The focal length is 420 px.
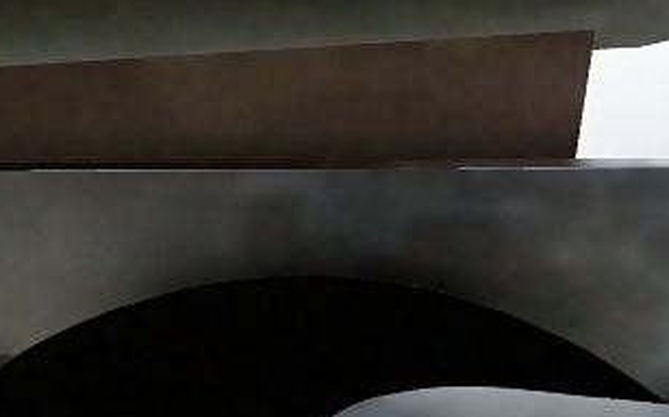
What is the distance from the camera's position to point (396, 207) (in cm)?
9.3

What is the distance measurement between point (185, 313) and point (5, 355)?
67mm

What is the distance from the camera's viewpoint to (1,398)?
5.3cm

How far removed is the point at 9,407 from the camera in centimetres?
5.5

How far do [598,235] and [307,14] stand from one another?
0.073m

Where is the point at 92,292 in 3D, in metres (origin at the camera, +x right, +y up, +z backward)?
(-0.064, -0.023, -0.099)

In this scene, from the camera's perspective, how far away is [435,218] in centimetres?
9.3

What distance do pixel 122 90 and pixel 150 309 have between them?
67 mm

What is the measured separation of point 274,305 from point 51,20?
0.068m

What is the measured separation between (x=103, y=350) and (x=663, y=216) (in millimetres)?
113

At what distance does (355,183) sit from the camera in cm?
9.2

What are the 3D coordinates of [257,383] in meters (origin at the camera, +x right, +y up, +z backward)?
(-0.019, -0.041, -0.092)

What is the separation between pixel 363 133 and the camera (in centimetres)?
11.4

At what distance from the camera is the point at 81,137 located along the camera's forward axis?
11.6 cm

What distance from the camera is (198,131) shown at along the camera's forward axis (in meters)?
0.115

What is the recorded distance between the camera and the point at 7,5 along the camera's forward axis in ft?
0.190

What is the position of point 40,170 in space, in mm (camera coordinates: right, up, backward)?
(-72, 8, -93)
